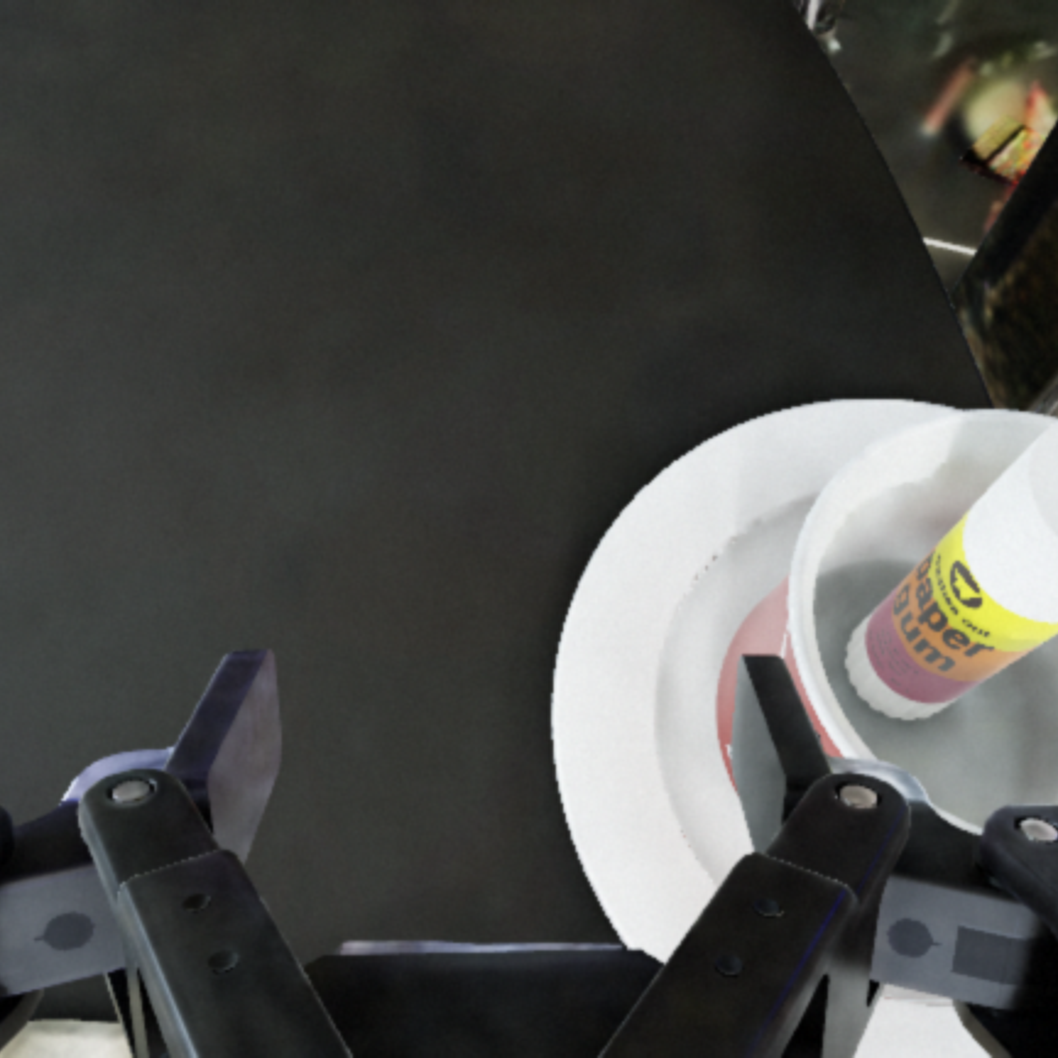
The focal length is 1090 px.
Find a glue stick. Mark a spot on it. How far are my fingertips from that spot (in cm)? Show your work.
Where the fingertips would meet: at (504, 683), depth ~ 18.4 cm
Glue stick: at (912, 630), depth ~ 25.0 cm
Forward = object depth - fingertip depth = 25.0 - 18.4 = 6.6 cm
Right of the fingertips ~ 9.2 cm
Down from the fingertips ~ -0.3 cm
Total distance = sqrt(forward**2 + right**2 + down**2) = sqrt(6.6**2 + 9.2**2 + (-0.3)**2) = 11.3 cm
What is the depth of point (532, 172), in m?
0.375
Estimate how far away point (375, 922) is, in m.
0.283
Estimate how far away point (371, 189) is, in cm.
37.2
